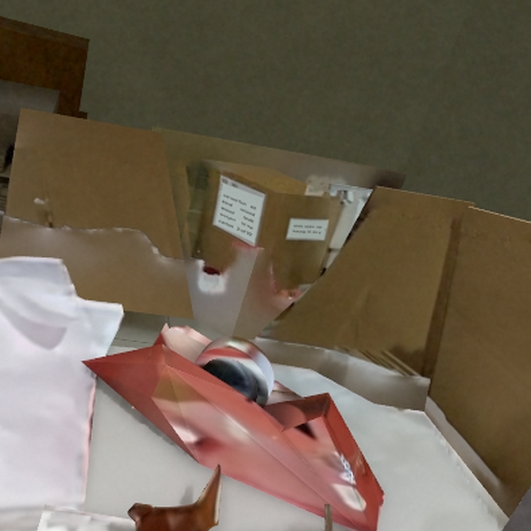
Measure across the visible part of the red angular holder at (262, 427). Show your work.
Real size: about 27.1 cm
Opposite edges: (143, 348), (381, 506)
Apparent size = sqrt((381 - 143)^2 + (506 - 348)^2) = 286 px
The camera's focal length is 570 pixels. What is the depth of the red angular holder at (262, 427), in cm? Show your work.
Depth = focal length * real size / apparent size = 570 * 27.1 / 286 = 54.0 cm
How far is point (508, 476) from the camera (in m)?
0.687
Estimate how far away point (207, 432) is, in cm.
52.9
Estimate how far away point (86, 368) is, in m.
0.610
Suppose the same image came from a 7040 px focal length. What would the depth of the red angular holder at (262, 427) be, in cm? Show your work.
Depth = focal length * real size / apparent size = 7040 * 27.1 / 286 = 667.1 cm
